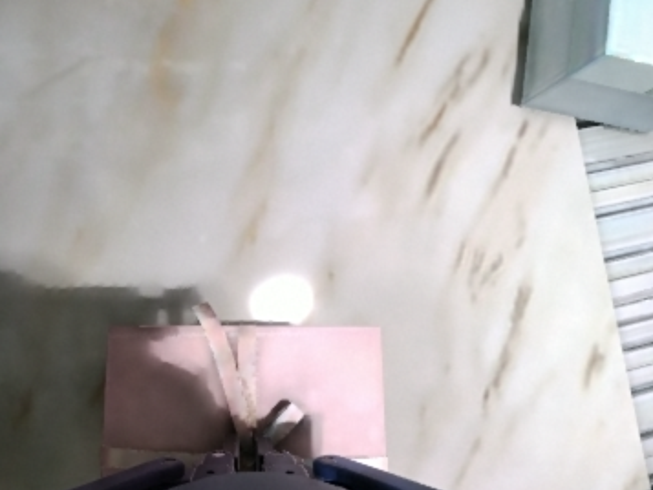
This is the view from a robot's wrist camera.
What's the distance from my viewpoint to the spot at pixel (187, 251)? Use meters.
0.277 metres
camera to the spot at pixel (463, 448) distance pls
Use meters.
0.332 metres
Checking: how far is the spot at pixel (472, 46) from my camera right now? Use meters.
0.406 metres
